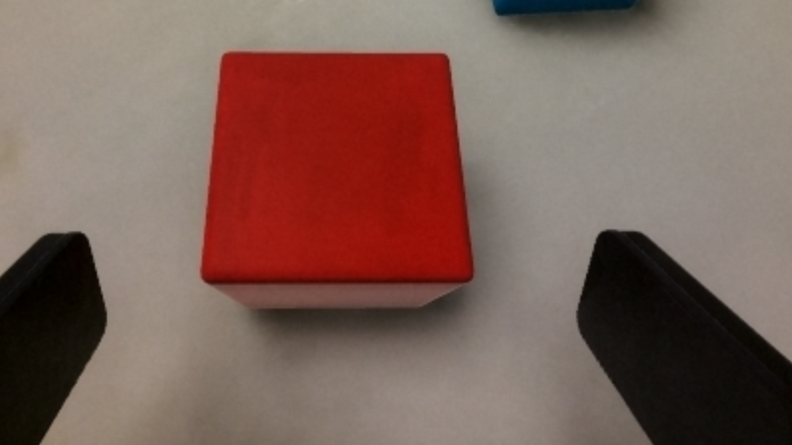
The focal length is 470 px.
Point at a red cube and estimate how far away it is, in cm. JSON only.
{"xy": [331, 159], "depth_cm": 9.2}
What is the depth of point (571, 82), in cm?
15.8
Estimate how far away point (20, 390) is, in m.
0.062
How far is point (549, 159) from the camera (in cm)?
14.7
